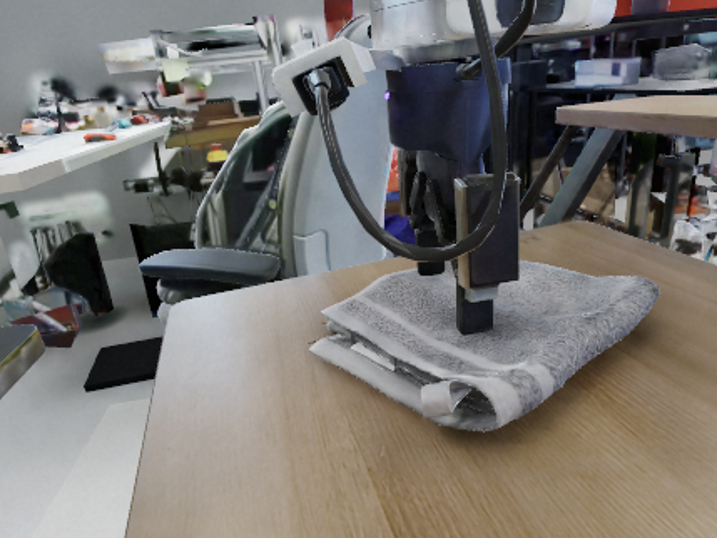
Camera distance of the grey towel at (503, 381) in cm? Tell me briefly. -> Measured from the camera, the grey towel at (503, 381) is 22.5 centimetres away.
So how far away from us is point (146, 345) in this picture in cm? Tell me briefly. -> Point (146, 345) appears at a camera distance of 180.1 centimetres.
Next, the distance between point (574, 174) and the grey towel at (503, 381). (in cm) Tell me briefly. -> A string stretched from point (574, 174) to the grey towel at (503, 381) would measure 40.1 centimetres.
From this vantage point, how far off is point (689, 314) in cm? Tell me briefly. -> The range from the camera to point (689, 314) is 32.4 centimetres.
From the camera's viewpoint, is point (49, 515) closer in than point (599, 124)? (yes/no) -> no
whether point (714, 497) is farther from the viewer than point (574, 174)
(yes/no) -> no
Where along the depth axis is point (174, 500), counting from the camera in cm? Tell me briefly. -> In camera coordinates, point (174, 500) has a depth of 22.6 centimetres.
